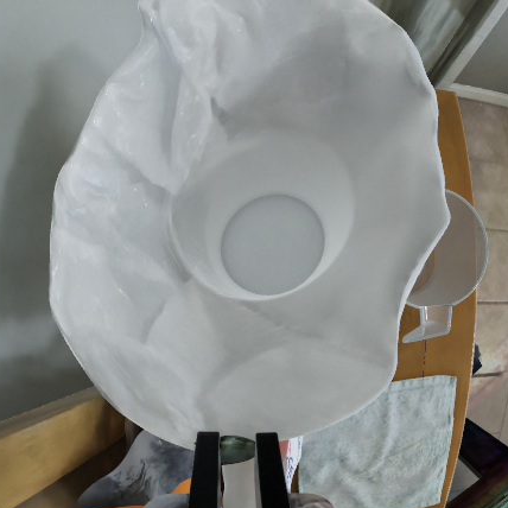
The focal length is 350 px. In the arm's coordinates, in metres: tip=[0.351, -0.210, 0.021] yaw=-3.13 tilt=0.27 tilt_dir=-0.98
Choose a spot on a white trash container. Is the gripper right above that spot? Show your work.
White trash container: at (315, 237)
Going straight down, the gripper lands at: (249, 419)
Error right in the image ≈ 0.051 m
Error up in the image ≈ 0.121 m
Image right, in the arm's axes = (cos(yaw), sin(yaw)) = (cos(-3.13), sin(-3.13)) = (-1.000, -0.012)
Image up, in the arm's axes = (-sin(yaw), cos(yaw)) = (0.012, -1.000)
Move = error right × image right + error up × image up = 0.051 × (-1.000, -0.012) + 0.121 × (0.012, -1.000) = (-0.050, -0.122) m
Target = tip + move = (0.351, -0.210) + (-0.050, -0.122) = (0.301, -0.332) m
Length of the move = √((-0.050)² + (-0.122)²) = 0.132 m
Lined up (within 0.02 m)? 0.132 ≥ 0.02, so no
